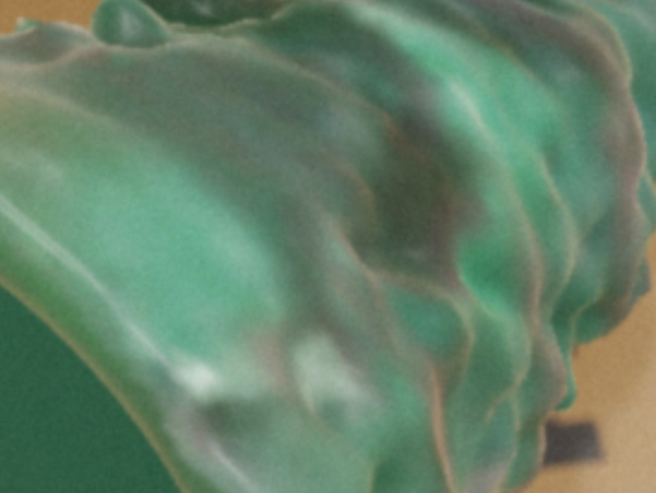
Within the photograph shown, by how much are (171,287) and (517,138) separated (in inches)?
3.19

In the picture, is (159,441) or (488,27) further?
(488,27)

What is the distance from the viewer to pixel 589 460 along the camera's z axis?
0.621 meters

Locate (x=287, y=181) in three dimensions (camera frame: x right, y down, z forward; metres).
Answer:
(-0.005, -0.007, 0.531)

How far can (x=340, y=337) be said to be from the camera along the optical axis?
0.524 m

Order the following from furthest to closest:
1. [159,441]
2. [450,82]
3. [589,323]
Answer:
[589,323] > [450,82] > [159,441]

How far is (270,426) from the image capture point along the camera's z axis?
20.04 inches

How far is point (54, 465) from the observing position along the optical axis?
587mm

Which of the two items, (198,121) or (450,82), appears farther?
(450,82)

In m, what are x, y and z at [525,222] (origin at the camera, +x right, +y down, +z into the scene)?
(0.024, -0.003, 0.567)

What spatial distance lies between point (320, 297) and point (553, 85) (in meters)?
0.075

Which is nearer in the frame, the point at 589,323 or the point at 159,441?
the point at 159,441

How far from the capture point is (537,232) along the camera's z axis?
0.573m

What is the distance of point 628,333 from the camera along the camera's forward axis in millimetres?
634

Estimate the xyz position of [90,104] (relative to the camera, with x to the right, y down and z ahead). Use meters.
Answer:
(-0.027, -0.016, 0.527)

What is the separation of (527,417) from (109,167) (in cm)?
8.4

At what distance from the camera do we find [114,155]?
51.7cm

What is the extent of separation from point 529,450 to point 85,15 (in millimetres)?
110

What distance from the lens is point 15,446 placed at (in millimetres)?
585

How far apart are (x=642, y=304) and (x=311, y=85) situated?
0.333 ft

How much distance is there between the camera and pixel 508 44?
1.921 feet

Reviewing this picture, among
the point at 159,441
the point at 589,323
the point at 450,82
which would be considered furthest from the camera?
the point at 589,323

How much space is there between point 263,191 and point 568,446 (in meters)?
0.109
